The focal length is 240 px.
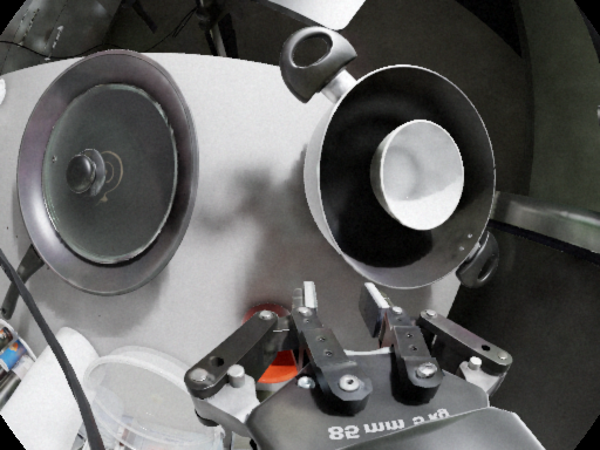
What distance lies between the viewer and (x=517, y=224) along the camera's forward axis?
344mm

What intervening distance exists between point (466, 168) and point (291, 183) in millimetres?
255

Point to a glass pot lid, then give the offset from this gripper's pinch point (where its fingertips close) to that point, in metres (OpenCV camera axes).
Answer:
[96, 158], offset (-0.269, -0.128, 0.051)

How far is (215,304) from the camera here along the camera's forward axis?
32.4 cm

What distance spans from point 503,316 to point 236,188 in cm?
52.7

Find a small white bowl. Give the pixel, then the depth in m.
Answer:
[406, 163], 0.320 m

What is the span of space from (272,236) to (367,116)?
8.17 inches

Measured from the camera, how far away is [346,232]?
33.0cm

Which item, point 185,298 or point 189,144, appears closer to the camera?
point 189,144

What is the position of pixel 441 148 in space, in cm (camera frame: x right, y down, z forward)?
(18.6, -10.1, 27.4)

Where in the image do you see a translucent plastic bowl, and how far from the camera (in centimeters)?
[159, 362], 29.2 centimeters

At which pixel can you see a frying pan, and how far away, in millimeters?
(178, 114), 246 millimeters

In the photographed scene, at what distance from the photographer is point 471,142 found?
26.1 centimetres

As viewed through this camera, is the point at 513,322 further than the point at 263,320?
Yes

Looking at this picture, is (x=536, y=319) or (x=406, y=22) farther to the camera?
(x=406, y=22)

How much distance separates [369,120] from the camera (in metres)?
0.304

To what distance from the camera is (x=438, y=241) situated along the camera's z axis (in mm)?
315

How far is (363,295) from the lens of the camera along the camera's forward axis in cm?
15.4

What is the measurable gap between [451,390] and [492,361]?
0.028 metres

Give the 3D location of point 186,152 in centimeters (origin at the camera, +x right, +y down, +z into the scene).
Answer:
(-13.5, -8.6, 26.1)

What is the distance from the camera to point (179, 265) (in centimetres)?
30.4
